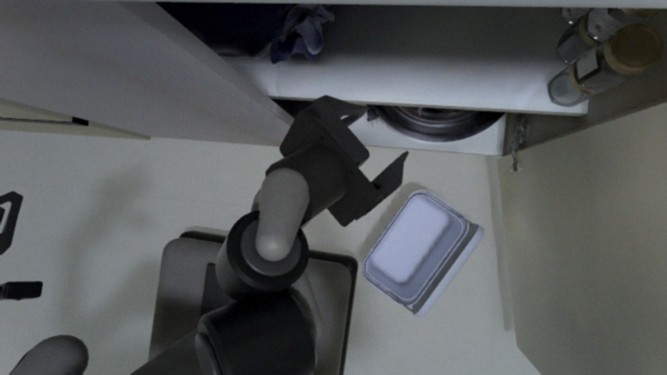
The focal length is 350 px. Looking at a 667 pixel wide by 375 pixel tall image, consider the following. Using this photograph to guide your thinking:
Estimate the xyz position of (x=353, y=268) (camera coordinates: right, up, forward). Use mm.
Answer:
(51, -201, 879)

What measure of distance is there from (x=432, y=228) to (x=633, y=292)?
55.0cm

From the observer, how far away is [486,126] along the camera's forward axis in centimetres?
72.7

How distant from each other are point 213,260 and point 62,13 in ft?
2.210

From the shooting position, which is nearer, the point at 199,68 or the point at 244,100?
the point at 199,68

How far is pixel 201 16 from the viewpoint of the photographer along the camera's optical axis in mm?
455

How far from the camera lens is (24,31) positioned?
0.915 feet

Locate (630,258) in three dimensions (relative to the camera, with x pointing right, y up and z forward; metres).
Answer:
(0.334, -0.079, 0.398)

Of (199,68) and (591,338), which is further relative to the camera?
(591,338)

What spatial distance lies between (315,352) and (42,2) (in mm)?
281

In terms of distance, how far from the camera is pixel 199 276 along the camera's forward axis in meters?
0.841

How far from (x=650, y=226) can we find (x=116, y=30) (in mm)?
519

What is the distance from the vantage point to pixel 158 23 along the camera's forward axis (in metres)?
0.253

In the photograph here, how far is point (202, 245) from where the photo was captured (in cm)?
86.4

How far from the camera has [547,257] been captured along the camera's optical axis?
2.006 feet

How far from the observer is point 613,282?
43.4 centimetres

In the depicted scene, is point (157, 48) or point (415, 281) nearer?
point (157, 48)
